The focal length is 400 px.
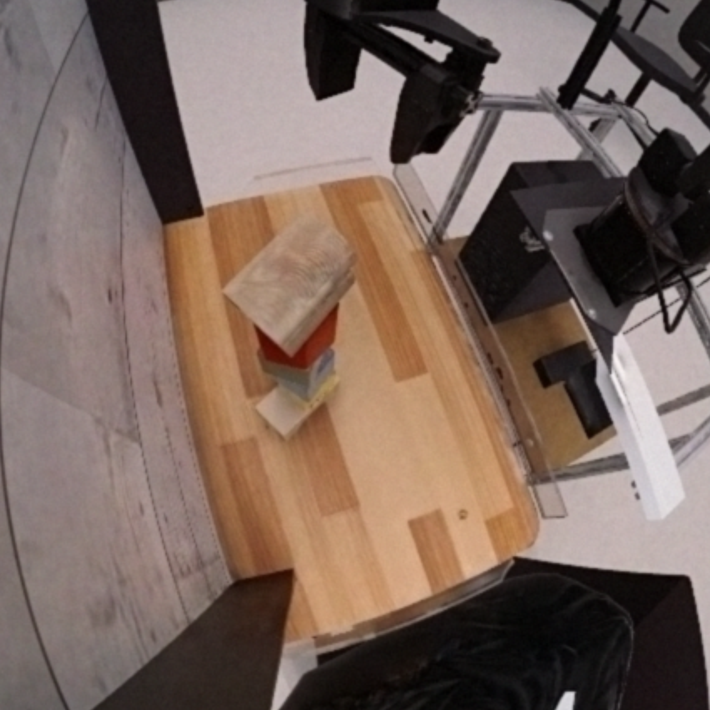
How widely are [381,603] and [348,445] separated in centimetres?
12.8

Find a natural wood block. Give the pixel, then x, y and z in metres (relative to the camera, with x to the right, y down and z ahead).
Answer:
[294,298], at (-0.021, -0.020, 0.138)

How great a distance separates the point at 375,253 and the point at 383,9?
27.0 cm

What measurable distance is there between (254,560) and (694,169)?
1.467ft

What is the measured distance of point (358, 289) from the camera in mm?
354

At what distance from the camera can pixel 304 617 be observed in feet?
0.834

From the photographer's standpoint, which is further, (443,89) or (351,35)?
(351,35)

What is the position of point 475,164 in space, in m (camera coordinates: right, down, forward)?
(0.204, -0.314, 0.600)

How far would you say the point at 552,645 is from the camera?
0.948 ft

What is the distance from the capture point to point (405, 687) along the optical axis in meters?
0.327

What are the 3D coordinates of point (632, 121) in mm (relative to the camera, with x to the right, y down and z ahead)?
(510, -409, 521)

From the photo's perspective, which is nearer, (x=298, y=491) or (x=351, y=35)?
(x=351, y=35)

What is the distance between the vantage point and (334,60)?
0.156 metres

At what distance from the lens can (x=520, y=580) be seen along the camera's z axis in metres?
0.498

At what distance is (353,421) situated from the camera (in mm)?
312

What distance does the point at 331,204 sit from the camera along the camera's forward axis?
385 millimetres

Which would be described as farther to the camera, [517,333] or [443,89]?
[517,333]

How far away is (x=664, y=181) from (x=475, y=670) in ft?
1.574
